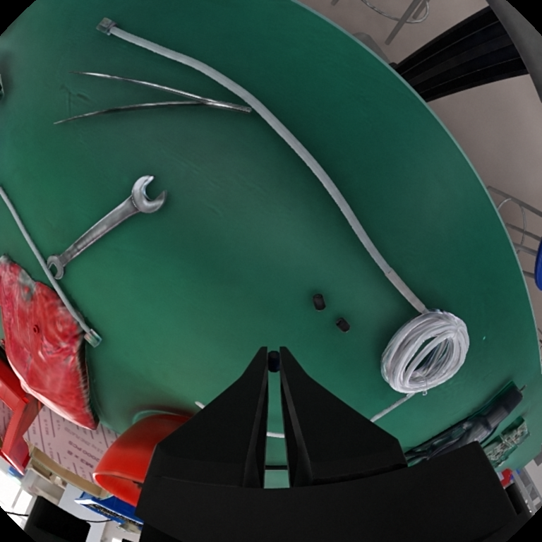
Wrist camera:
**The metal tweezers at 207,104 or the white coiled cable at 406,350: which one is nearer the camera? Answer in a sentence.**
The nearer one is the metal tweezers.

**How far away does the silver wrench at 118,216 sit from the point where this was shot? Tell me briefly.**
12.9 centimeters from the camera.

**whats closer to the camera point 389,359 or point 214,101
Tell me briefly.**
Looks like point 214,101.

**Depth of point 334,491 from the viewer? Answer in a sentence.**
The camera is 2.9 centimeters from point 334,491.

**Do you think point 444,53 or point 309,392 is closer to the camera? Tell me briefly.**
Should be point 309,392.

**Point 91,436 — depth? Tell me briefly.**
Around 19.7 centimeters.

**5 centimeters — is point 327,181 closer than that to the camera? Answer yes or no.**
No

